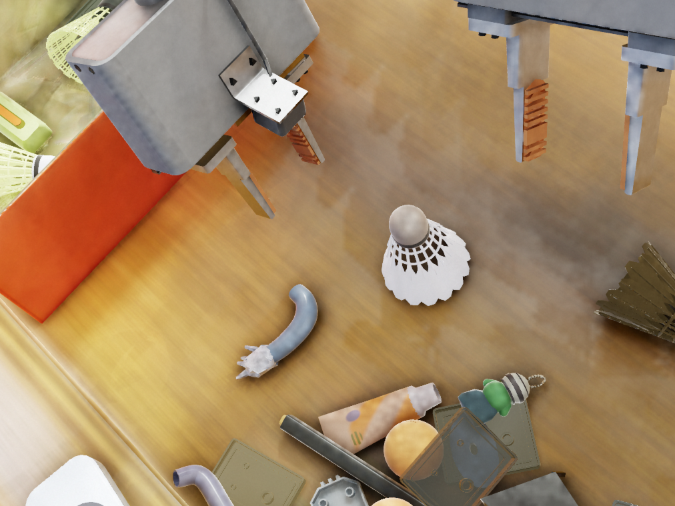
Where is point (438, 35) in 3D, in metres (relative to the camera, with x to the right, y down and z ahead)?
(0.080, -0.173, 0.839)

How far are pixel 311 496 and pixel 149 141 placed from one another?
265mm

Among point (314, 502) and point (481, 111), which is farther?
point (481, 111)

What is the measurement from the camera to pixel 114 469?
64.6cm

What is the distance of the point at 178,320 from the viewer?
0.79 metres

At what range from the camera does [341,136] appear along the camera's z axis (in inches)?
32.34

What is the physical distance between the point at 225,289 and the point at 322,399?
120mm

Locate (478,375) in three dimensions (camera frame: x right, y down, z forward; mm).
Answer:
(95, 82, 708)

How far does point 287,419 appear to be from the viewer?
71.3 centimetres

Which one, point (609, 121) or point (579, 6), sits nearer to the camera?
point (579, 6)

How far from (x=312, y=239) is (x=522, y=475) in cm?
23.5

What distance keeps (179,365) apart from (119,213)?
0.13m

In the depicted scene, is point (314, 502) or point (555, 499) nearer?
point (555, 499)

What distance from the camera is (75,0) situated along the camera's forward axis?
3.121ft

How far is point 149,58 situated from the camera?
0.58 metres

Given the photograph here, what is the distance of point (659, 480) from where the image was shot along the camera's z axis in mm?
649

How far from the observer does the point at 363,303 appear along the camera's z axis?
0.75 m
